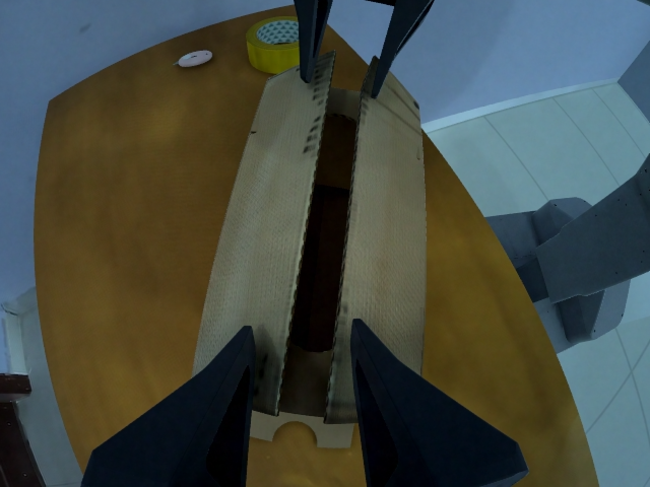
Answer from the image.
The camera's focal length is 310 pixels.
Compute the depth of the small pale box cutter located at (192, 60) in camera coordinates. In m, please. Roughly is fine.
0.41

Has the point at (416, 294) got more than 0.3 meters of space between it and the camera? Write 1 for yes and 0 for no.
0

In terms of distance to the camera, which is greater: the point at (494, 464) or the point at (311, 158)?
point at (311, 158)

